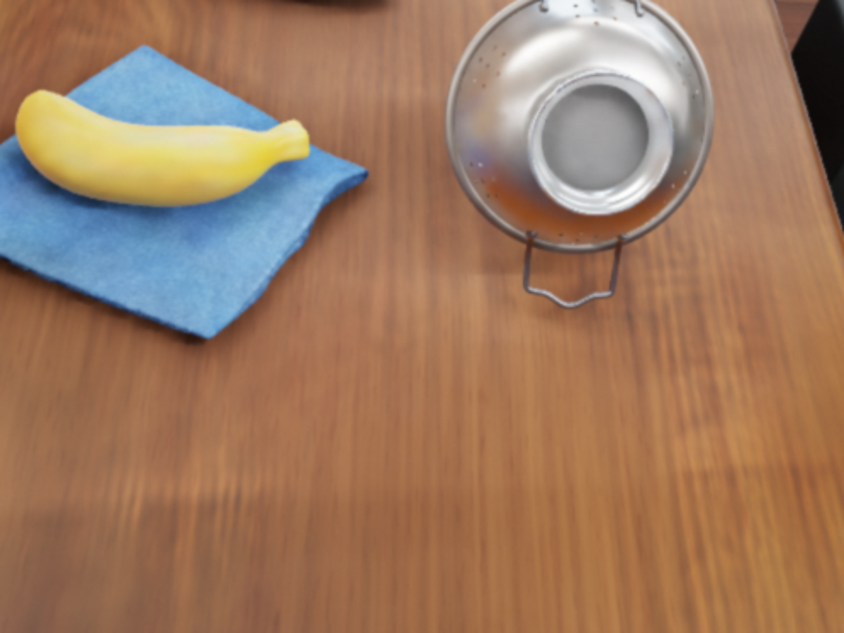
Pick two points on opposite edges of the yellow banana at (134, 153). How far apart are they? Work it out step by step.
Physical size: about 8.6 cm
Edges: (16, 139), (268, 169)
Size in pixels = sqrt((268 - 16)^2 + (169 - 139)^2) = 254 px
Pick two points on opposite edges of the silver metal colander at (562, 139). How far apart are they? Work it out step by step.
Physical size: about 9.7 cm
Edges: (496, 227), (662, 9)
Size in pixels = sqrt((662 - 496)^2 + (227 - 9)^2) = 274 px
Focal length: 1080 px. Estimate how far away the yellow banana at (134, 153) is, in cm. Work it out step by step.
Depth = focal length * physical size / size in pixels = 1080 * 8.6 / 254 = 36.6 cm
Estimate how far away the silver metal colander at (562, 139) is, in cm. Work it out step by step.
Depth = focal length * physical size / size in pixels = 1080 * 9.7 / 274 = 38.2 cm
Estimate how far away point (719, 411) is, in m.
0.399
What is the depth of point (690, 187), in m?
0.397
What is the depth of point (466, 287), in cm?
41.2
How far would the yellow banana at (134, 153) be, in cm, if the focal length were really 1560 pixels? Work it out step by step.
Depth = focal length * physical size / size in pixels = 1560 * 8.6 / 254 = 52.8 cm
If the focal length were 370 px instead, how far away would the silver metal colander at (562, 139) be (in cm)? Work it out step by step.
Depth = focal length * physical size / size in pixels = 370 * 9.7 / 274 = 13.1 cm
